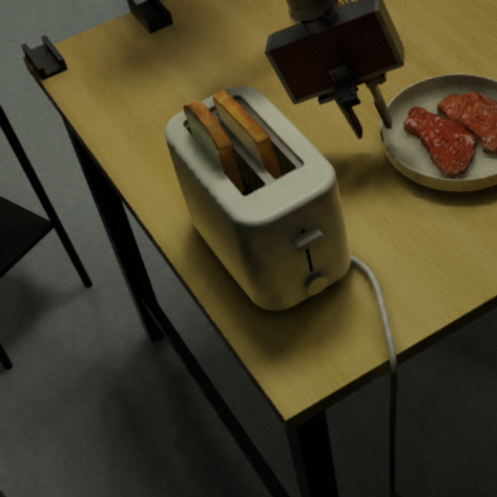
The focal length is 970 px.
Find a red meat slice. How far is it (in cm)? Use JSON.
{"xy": [448, 133], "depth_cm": 128.9}
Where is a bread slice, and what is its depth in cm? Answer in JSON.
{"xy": [249, 126], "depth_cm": 106.8}
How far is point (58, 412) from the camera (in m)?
1.95
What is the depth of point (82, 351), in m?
2.04
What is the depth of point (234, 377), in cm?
196.7
